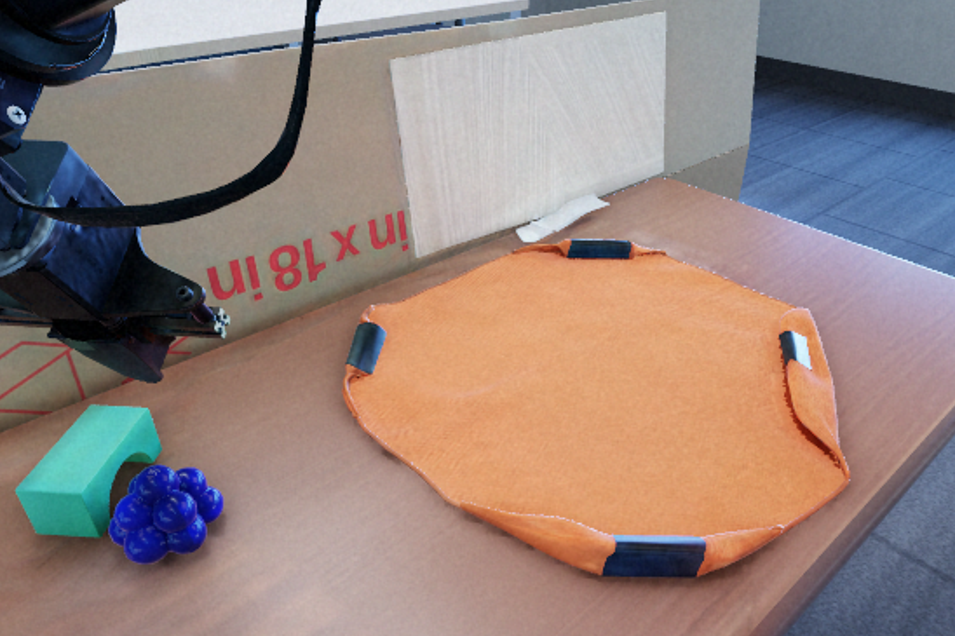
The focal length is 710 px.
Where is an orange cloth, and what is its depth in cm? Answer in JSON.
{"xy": [661, 372], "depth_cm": 43.8}
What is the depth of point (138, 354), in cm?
29.2
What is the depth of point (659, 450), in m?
0.379
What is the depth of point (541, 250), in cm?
57.1
